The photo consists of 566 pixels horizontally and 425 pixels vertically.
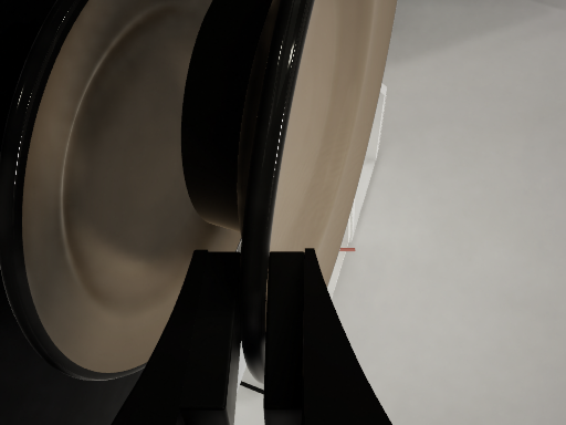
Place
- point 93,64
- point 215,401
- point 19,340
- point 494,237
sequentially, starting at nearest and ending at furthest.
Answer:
point 215,401
point 93,64
point 19,340
point 494,237

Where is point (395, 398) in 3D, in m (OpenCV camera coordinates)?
(0.153, 0.255, 0.568)

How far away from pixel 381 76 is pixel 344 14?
0.070 m

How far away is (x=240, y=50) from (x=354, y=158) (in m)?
0.160

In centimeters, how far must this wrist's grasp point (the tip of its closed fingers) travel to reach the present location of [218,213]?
5.5

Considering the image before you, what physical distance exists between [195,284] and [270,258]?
22mm

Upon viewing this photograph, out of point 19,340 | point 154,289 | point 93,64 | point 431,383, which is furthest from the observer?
point 431,383

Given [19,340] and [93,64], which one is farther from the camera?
[19,340]

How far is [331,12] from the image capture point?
20.4cm

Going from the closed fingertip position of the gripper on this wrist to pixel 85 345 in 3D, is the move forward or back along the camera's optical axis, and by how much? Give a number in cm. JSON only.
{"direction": "forward", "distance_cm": 5.8}

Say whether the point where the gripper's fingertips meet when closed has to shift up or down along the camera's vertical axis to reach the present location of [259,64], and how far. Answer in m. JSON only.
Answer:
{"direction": "up", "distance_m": 0.061}

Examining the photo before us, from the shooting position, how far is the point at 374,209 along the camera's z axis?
2.186 ft

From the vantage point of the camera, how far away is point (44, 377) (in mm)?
239

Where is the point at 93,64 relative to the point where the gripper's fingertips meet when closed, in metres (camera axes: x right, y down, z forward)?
(-0.062, -0.072, 0.028)

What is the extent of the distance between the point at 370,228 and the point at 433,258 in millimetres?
103

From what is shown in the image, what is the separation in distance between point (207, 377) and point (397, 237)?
1.930 ft

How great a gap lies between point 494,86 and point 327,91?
59.6 centimetres

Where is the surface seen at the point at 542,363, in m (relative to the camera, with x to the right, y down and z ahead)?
(0.348, 0.203, 0.557)

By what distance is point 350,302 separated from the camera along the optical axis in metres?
0.621

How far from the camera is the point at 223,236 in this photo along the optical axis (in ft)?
1.037

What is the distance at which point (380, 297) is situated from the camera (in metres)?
0.617

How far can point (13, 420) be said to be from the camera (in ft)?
0.736

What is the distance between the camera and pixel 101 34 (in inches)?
5.91

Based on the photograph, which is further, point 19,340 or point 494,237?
point 494,237

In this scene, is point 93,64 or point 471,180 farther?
point 471,180

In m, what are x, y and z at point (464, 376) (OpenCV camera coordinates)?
(0.248, 0.223, 0.565)

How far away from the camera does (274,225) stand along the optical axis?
0.659 feet
